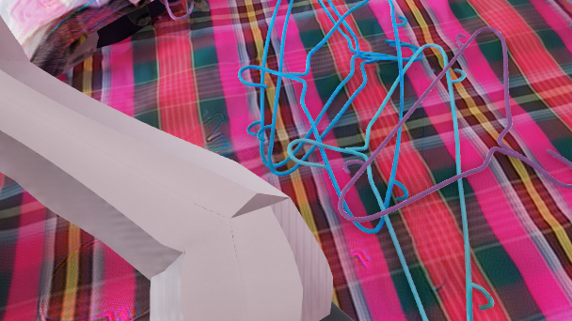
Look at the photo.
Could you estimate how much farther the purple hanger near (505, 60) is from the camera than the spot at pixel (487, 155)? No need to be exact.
about 8 cm
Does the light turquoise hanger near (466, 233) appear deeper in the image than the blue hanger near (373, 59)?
nope
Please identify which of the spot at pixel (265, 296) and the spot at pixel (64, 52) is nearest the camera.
the spot at pixel (265, 296)
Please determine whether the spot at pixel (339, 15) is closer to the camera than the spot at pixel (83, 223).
nope
